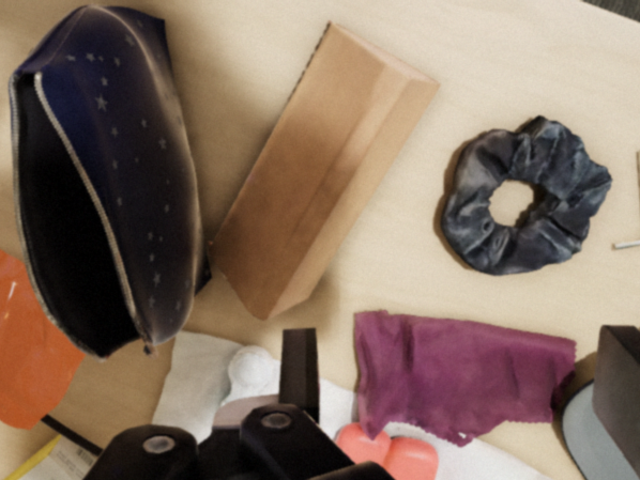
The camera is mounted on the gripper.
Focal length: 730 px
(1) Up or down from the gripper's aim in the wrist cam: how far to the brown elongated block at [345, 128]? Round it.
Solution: up 2 cm
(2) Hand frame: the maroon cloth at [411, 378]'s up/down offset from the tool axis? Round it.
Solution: down 15 cm
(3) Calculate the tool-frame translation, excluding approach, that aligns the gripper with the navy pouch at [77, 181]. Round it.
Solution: left 17 cm / down 2 cm
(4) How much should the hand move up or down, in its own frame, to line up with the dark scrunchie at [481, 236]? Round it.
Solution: down 5 cm
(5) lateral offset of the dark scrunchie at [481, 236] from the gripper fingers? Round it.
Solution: right 7 cm
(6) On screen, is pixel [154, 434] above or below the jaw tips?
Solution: below
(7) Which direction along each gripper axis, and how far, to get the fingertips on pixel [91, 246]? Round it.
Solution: left 17 cm / down 6 cm / forward 27 cm
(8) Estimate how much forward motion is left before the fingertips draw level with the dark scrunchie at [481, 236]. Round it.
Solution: approximately 26 cm
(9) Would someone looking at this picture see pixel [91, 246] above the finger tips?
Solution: yes
